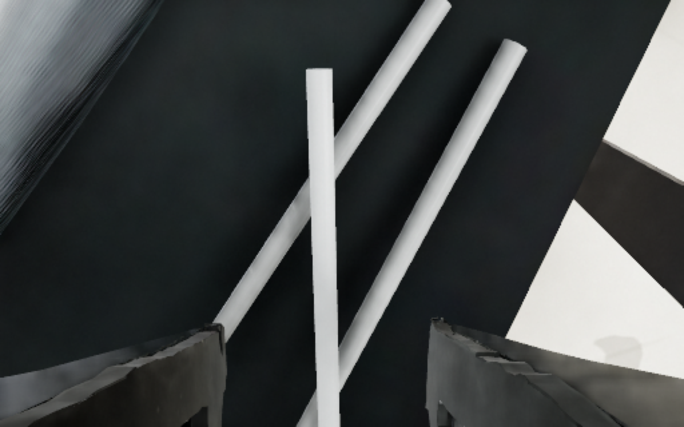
camera depth of the spot at column 297, row 322 (millimetres): 130
larger camera distance the thin white rod at pixel column 485, row 90 or the spot at column 416, row 364: spot at column 416, row 364
range to the spot at column 226, row 74 (millimetres): 115
viewer distance to the spot at column 356, row 82 (millimetres): 113
the spot at column 311, row 343 z-depth (millimetres): 131
the spot at column 190, row 356 distance to camera (millimetres): 71
line length the thin white rod at pixel column 485, row 90 to the spot at column 356, row 82 (millimetres): 25
